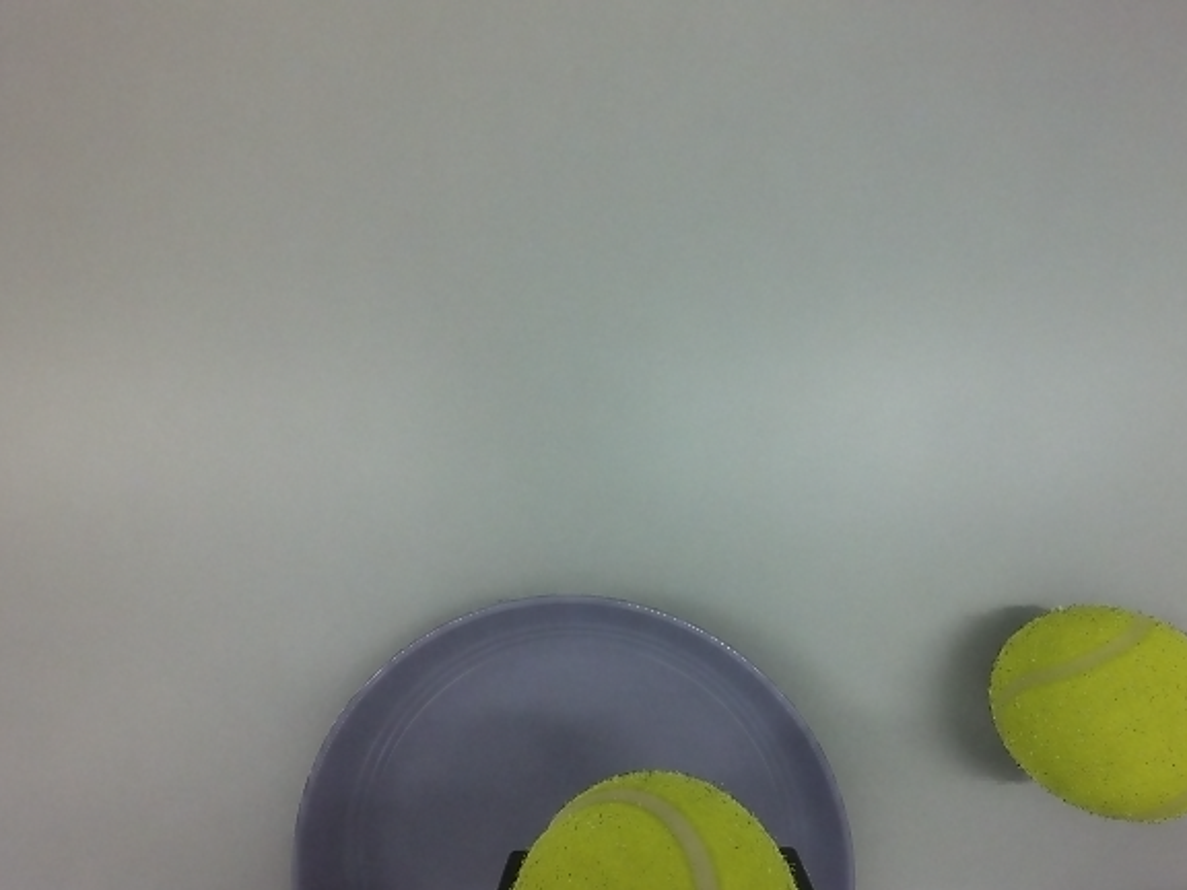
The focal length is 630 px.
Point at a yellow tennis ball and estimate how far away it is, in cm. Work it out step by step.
Location: (1136, 715)
Endpoints: (1097, 815), (1138, 611)
Apparent size = √((1138 − 1097)² + (815 − 611)²) = 208 px
Actual size ≈ 6.5 cm
Distance = focal length × actual size ÷ apparent size = 630 × 6.5 ÷ 208 = 19.7 cm
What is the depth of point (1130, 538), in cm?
24.4
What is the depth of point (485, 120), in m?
0.253
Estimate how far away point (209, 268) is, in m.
0.257
